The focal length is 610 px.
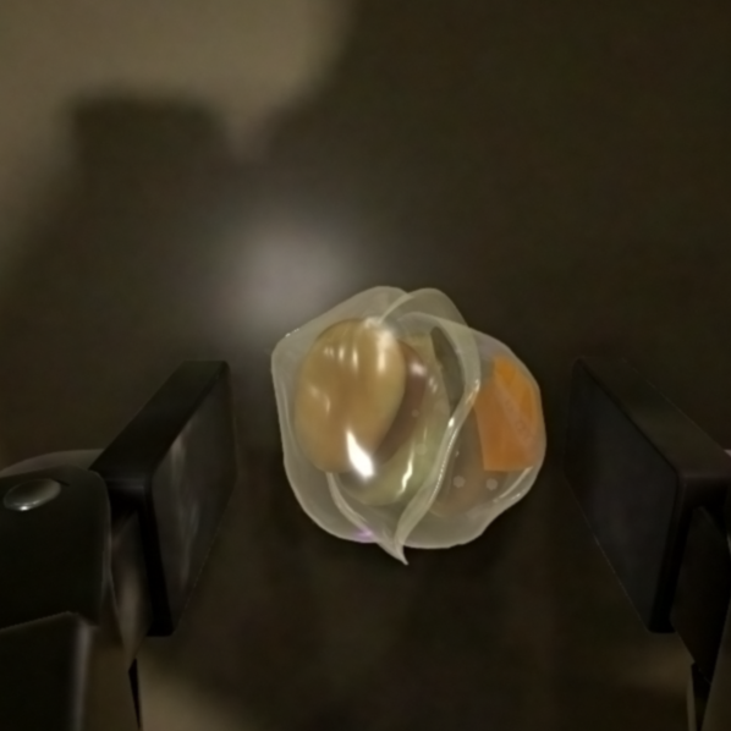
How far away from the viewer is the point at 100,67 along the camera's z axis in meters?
0.10

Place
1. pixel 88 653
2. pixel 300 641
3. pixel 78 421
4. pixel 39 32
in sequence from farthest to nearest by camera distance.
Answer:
pixel 300 641
pixel 78 421
pixel 39 32
pixel 88 653

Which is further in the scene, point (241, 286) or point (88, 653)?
point (241, 286)

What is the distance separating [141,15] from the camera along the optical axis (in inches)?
3.72

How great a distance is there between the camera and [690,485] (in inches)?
2.42

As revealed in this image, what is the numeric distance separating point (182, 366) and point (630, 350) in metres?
0.08

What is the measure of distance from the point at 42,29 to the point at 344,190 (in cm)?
5.3

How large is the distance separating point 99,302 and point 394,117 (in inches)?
2.45

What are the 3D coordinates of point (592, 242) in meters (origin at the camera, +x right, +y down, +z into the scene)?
(0.040, -0.022, 0.105)

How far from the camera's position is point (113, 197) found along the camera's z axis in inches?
4.14

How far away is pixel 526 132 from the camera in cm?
9.9

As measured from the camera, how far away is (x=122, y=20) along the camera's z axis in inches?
3.73

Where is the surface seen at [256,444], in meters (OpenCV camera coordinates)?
(-0.022, 0.016, 0.123)

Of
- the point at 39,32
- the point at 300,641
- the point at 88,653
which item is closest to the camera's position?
the point at 88,653

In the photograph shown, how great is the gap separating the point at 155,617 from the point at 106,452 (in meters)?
0.02

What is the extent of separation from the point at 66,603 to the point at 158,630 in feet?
0.10

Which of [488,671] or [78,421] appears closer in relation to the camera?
[78,421]

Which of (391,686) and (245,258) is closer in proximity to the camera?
(245,258)

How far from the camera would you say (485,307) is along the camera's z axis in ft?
0.36

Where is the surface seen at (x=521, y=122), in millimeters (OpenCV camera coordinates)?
(26, -40, 99)

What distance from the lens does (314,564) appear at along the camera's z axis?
13.3 cm

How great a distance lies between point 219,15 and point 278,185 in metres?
0.03

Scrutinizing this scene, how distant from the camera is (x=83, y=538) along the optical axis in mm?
48
